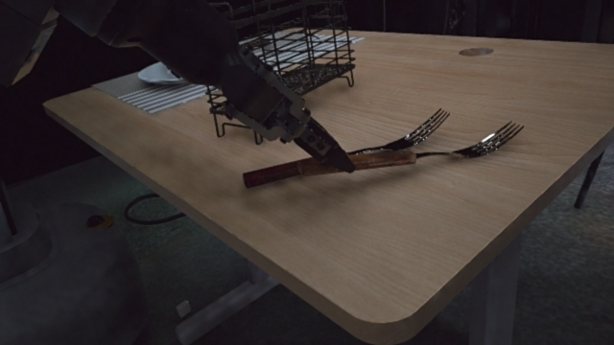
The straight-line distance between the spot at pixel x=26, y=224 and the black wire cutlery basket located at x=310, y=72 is 77.7 cm.
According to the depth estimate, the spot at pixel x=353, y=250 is 29.6 cm from the camera.
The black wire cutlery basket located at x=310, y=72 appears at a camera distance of 51.4 cm.
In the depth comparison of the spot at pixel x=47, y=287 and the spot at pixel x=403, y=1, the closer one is the spot at pixel x=47, y=287.
